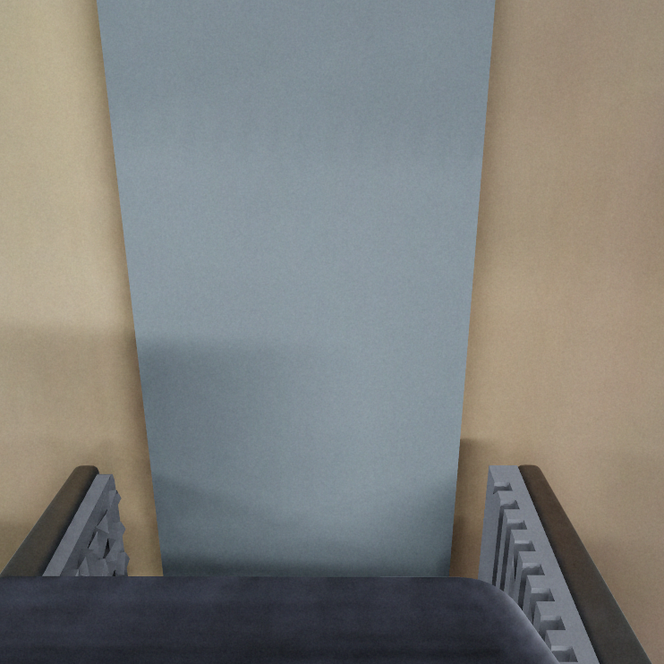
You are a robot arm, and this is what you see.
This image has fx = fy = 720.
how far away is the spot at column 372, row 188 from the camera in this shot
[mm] Approximately 88mm.
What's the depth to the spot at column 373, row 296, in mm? Approximately 93mm.
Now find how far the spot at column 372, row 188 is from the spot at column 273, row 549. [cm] Approximately 5.6cm.
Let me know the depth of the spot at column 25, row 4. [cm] Approximately 9.3cm.
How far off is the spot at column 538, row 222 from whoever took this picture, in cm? Approximately 10.4cm.
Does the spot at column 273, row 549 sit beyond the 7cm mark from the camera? Yep.
